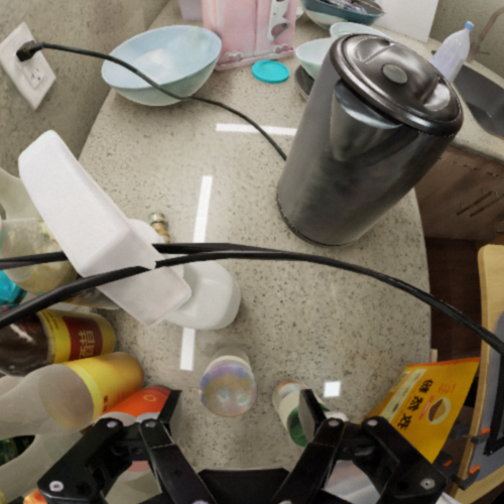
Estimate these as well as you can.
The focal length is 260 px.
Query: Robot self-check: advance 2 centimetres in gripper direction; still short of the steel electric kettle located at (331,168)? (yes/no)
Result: yes
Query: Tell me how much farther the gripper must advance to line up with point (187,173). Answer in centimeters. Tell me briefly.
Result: 22.2 centimetres.
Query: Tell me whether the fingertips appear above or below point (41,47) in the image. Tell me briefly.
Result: In the image, the fingertips are below point (41,47).
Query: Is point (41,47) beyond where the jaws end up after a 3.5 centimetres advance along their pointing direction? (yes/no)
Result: no
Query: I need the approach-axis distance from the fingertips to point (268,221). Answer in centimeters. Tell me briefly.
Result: 20.3 centimetres in the pointing direction.
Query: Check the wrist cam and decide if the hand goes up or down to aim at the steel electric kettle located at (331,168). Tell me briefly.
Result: Up, in its own frame.
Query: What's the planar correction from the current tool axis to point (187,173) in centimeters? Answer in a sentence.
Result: Move 8.1 centimetres to the left and 21.4 centimetres up to align with point (187,173).
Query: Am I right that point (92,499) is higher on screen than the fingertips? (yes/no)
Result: No.
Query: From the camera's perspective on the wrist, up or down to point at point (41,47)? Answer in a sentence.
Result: Move up in the image.
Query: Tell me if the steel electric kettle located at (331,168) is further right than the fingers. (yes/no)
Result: yes
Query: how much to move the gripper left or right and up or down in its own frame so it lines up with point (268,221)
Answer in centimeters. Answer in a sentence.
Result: Aligning the claw with point (268,221) in gripper coordinates takes 3.9 centimetres to the right and 13.9 centimetres up.
